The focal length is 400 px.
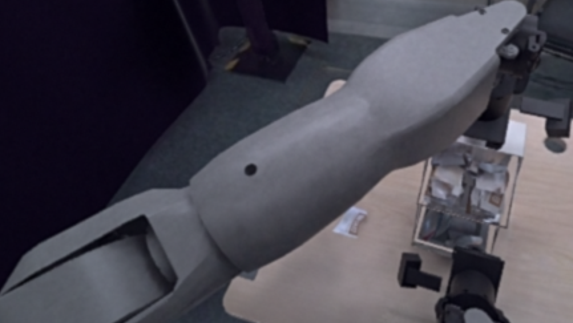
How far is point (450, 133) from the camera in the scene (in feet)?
1.161

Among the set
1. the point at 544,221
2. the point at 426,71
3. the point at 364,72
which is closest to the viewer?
the point at 426,71

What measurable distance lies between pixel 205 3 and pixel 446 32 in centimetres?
202.7

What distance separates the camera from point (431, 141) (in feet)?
1.129

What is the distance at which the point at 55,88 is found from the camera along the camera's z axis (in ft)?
4.673

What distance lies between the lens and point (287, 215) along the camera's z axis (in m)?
0.324

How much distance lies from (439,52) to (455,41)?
18 mm

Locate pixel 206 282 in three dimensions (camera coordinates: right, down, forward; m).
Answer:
(-0.055, 0.089, 0.339)

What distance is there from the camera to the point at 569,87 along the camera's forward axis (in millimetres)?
1749

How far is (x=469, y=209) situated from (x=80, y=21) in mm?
1380

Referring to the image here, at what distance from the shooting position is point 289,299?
74.0 centimetres

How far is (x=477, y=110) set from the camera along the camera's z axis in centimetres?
36.3

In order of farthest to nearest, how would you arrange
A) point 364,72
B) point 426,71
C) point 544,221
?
point 544,221, point 364,72, point 426,71

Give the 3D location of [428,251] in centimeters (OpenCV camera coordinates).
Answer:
(26.6, 16.4, 72.8)

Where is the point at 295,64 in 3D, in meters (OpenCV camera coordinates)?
(0.068, -0.539, 2.201)

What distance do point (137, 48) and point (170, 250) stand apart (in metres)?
1.491

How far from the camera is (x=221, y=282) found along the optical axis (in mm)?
349

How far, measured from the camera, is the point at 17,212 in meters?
1.431

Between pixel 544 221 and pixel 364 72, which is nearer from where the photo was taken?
pixel 364 72

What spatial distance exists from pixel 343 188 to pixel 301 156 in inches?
1.72

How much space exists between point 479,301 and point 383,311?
0.782 ft

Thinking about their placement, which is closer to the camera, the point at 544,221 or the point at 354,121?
the point at 354,121

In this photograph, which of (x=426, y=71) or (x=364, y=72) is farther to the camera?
(x=364, y=72)
